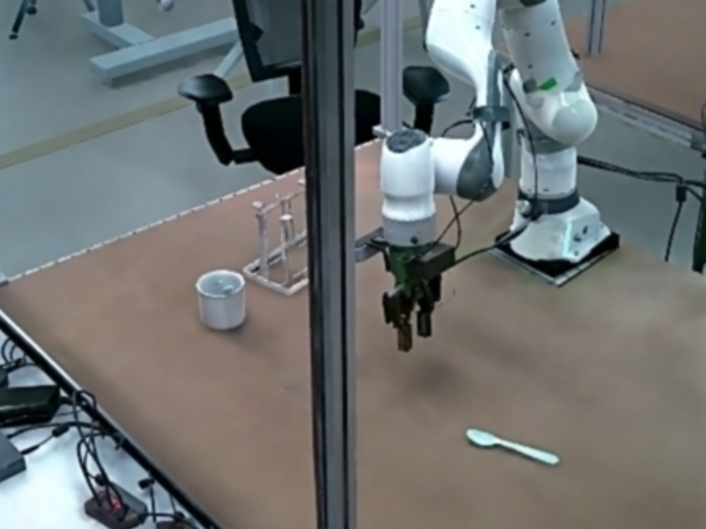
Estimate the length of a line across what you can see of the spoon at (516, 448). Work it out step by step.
True size ≈ 16.2 cm
Endpoints: (466, 434), (559, 460)
Size in the image = √((559 − 466)² + (460 − 434)²) = 97 px
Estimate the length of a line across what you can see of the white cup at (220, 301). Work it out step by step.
True size ≈ 12.3 cm
Endpoints: (220, 270), (220, 329)
Size in the image = 329 − 270 = 59 px
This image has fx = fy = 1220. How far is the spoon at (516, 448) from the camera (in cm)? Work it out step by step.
Distance = focal length × true size ÷ size in the image = 1220 × 16.2 ÷ 97 = 203.8 cm
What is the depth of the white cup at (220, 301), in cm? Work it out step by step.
Distance = focal length × true size ÷ size in the image = 1220 × 12.3 ÷ 59 = 254.3 cm
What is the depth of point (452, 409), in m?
2.169
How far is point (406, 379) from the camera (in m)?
2.249
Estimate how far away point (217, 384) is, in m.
2.259
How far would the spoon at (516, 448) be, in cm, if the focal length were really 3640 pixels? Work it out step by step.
Distance = focal length × true size ÷ size in the image = 3640 × 16.2 ÷ 97 = 607.9 cm
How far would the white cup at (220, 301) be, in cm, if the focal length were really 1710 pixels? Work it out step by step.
Distance = focal length × true size ÷ size in the image = 1710 × 12.3 ÷ 59 = 356.5 cm
